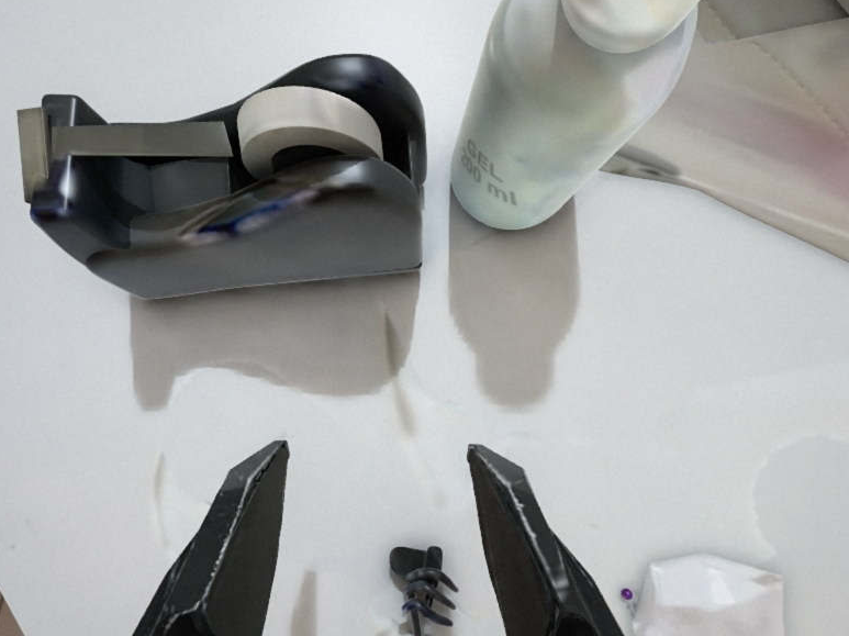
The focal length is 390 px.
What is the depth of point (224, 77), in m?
0.192
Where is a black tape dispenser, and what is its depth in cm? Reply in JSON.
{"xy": [311, 142], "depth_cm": 11.2}
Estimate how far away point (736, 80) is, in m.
0.187
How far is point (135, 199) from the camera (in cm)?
14.0
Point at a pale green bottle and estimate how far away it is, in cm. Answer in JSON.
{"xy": [549, 108], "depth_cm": 11.2}
